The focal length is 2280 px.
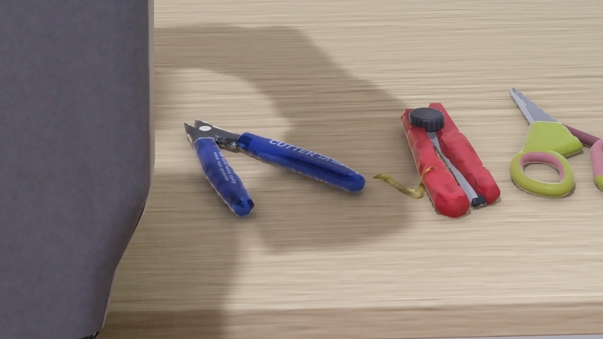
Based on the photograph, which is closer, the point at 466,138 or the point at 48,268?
the point at 48,268

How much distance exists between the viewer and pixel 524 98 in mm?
1490

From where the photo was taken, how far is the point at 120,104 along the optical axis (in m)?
1.04

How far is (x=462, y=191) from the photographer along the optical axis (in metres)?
1.34

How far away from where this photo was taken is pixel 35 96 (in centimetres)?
102.9

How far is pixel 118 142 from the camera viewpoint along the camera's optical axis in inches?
40.95

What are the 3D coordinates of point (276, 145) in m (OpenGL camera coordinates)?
(-0.016, 0.015, -1.407)

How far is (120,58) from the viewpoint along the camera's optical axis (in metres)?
1.03

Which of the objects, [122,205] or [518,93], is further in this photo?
[518,93]

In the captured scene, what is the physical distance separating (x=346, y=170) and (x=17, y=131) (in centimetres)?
37.8

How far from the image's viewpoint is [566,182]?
137.1cm

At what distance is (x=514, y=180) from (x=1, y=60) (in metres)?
0.45

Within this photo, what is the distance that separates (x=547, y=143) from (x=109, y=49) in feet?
1.50

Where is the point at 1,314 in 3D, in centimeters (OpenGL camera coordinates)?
(-13.9, -6.7, -105.3)

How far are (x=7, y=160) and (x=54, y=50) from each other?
5.6 cm

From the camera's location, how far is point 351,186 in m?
1.37

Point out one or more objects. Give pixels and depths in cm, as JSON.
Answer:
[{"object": "blue handled pliers", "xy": [209, 141], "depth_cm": 141.2}]
